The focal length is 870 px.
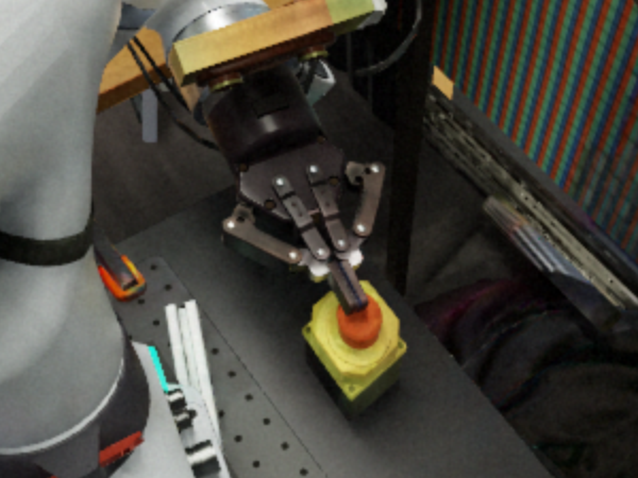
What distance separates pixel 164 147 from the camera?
6.556ft

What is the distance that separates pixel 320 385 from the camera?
0.697 meters

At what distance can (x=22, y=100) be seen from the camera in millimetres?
337

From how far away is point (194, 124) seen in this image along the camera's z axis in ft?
6.693

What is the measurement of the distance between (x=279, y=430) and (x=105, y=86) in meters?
0.381

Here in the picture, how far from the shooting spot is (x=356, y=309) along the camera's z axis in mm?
592

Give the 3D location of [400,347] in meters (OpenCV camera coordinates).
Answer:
(0.061, 0.081, 0.634)

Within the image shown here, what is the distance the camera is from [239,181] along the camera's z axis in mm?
614

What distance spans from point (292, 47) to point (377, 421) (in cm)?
29.5

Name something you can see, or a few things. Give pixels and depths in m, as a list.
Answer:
- emergency stop button (358, 345): 0.604 m

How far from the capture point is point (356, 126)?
6.641 ft

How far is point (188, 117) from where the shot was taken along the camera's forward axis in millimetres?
2053

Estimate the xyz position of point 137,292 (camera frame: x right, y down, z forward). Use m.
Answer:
(-0.150, 0.045, 0.723)

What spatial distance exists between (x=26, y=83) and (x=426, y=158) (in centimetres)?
166.5
